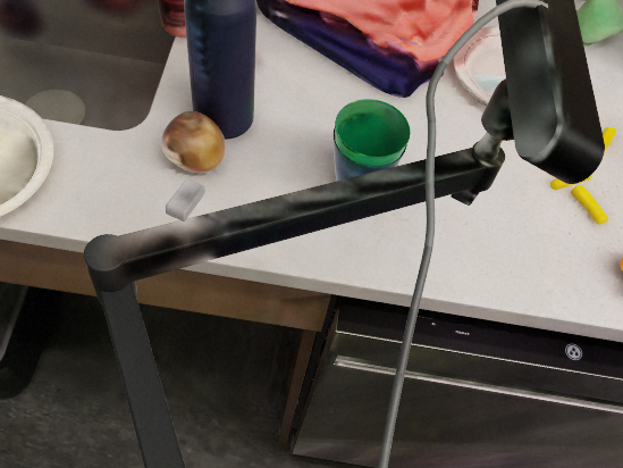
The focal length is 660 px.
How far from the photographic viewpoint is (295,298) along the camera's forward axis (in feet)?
2.58

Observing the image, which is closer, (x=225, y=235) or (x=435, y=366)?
(x=225, y=235)

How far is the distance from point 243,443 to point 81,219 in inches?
35.16

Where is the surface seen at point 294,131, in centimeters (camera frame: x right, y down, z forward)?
(-2.1, -12.4, 80.4)

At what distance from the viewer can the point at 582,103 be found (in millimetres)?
347

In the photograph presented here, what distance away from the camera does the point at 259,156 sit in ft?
2.55

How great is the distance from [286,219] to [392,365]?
0.48 meters

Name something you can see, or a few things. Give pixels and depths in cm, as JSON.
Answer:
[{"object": "dark purple cloth", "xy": [320, 31], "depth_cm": 86.8}, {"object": "shiny golden-brown ball", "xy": [195, 150], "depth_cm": 71.4}, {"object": "dark blue bottle", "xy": [232, 108], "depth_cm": 74.1}]

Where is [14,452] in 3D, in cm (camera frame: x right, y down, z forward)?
(-63.5, 46.7, 139.8)

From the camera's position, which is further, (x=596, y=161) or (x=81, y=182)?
(x=81, y=182)

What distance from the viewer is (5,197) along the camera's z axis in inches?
28.05

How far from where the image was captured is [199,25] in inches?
25.53

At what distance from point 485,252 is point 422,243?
7.1 centimetres

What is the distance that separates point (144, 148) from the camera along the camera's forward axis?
0.77 m

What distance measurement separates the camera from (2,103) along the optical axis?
0.75m

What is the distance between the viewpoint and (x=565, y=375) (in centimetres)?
75.6

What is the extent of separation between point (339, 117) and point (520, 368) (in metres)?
0.35
